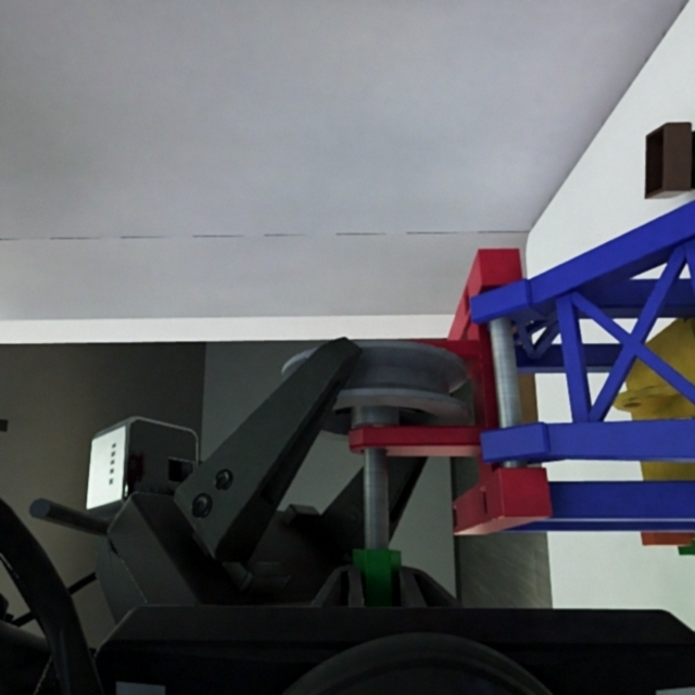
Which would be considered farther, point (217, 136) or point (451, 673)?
point (217, 136)

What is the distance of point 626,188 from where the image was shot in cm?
46.9

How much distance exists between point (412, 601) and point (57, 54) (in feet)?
1.534

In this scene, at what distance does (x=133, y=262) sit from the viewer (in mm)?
857

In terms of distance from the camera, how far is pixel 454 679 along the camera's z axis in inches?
3.12

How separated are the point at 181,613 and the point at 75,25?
437 millimetres

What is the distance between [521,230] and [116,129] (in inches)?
19.62

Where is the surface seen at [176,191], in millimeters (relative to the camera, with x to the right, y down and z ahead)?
(-193, -176, 639)

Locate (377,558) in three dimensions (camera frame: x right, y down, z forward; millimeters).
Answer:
(9, 67, 180)

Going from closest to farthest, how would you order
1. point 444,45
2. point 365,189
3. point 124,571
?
point 124,571
point 444,45
point 365,189

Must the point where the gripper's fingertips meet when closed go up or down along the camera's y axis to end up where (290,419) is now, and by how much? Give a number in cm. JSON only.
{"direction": "up", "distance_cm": 5.5}

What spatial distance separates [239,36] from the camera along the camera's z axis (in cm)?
41.2

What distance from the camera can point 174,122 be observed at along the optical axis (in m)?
0.512

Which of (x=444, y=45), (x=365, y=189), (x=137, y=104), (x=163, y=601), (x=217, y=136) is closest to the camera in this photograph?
(x=163, y=601)

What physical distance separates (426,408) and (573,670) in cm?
10.0

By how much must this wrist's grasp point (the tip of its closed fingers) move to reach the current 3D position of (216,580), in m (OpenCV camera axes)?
(-0.049, -0.009, -0.021)

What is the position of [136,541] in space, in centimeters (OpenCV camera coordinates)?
(-6.4, 5.9, 17.2)

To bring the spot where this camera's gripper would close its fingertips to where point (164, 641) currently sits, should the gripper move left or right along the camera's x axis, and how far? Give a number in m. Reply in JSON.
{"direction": "left", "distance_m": 0.041}

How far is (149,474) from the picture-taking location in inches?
9.74

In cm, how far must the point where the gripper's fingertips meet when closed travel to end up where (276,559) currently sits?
3.8

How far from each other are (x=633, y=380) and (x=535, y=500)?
0.409ft

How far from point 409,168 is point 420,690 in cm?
56.8

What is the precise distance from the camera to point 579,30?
407 mm

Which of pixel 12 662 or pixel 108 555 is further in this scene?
pixel 108 555

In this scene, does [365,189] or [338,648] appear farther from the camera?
[365,189]

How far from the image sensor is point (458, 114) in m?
0.501

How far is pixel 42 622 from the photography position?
0.084 meters
